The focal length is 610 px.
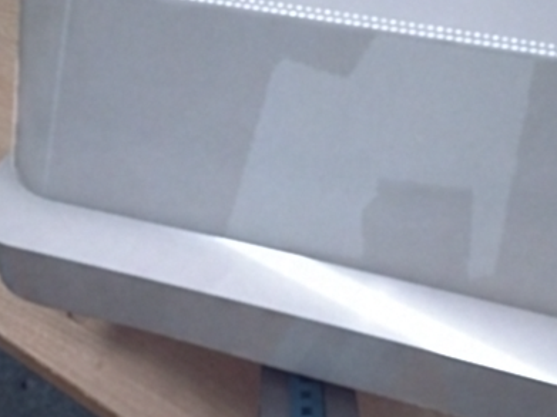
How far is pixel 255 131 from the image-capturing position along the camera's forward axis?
11.0 centimetres

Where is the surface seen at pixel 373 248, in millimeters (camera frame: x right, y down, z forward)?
(17, 7, 110)

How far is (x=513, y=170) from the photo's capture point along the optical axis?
0.101 m

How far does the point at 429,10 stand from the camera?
0.337ft

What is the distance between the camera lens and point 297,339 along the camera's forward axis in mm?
110

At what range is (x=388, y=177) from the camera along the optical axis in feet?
0.347

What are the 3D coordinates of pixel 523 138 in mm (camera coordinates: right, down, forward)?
(39, -11, 99)

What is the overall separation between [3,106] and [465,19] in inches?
9.37

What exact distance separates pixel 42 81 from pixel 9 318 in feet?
0.378

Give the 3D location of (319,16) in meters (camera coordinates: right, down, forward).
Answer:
(0.007, -0.032, 0.102)

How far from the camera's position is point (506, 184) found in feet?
0.332

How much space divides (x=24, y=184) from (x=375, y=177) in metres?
0.072

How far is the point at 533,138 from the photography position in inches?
3.88

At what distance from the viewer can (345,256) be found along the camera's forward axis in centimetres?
11.2

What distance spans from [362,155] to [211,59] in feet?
0.103

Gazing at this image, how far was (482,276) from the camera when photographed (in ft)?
0.348
